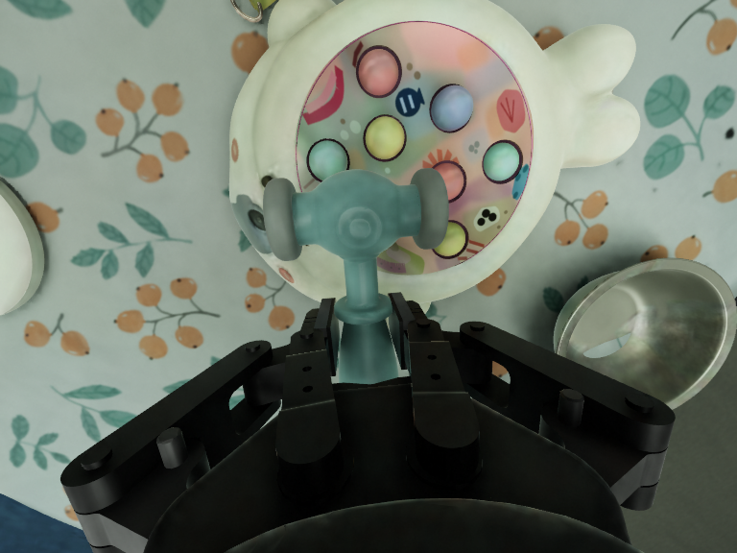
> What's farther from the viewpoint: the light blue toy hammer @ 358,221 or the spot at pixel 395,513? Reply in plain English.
Comparing the spot at pixel 395,513 and the light blue toy hammer @ 358,221, the more distant object is the light blue toy hammer @ 358,221.
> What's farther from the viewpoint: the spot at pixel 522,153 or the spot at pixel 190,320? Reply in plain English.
Comparing the spot at pixel 190,320 and the spot at pixel 522,153, the more distant object is the spot at pixel 190,320.
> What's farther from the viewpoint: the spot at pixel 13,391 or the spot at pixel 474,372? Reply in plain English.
Comparing the spot at pixel 474,372 and the spot at pixel 13,391, the more distant object is the spot at pixel 13,391.
